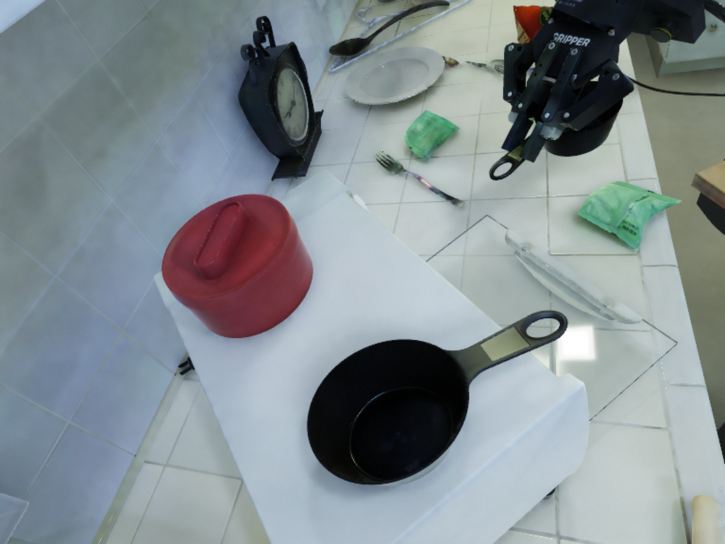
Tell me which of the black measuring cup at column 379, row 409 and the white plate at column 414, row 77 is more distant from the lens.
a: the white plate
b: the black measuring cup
a
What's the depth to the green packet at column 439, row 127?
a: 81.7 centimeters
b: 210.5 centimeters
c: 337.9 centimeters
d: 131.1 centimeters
a
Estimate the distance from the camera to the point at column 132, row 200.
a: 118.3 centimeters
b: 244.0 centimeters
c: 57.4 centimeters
c
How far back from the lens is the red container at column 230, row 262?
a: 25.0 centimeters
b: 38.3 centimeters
b
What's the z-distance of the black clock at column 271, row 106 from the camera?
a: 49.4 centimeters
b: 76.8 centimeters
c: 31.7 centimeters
b
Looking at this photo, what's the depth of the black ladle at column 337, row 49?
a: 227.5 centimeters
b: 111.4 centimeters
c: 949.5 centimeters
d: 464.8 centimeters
b
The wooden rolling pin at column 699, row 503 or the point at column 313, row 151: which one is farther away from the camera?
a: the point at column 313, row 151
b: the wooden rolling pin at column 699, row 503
a
